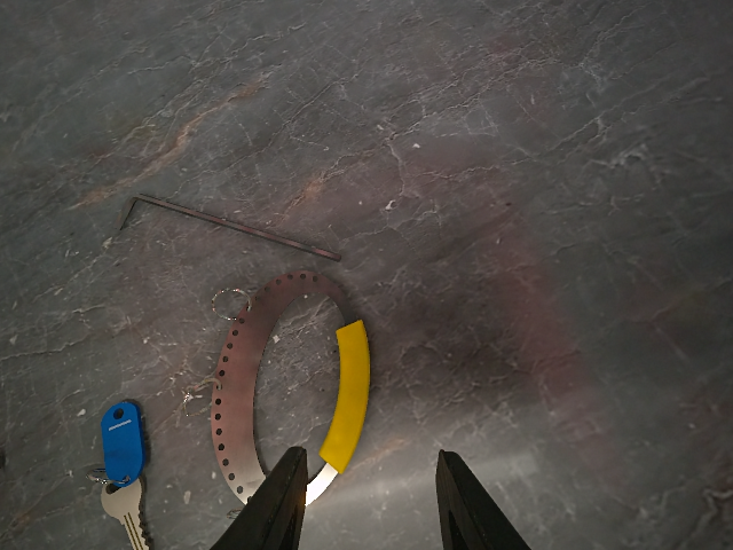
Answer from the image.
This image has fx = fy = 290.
Find the distance between the hex key at (252, 230) and the camera. [meters] 0.191 m
Given 0.08 m, is the keyring at (351, 370) nearer the camera than that? Write 1 for yes and 0 for no. 0
distance from camera to the blue key tag at (131, 438)? [meters] 0.171 m
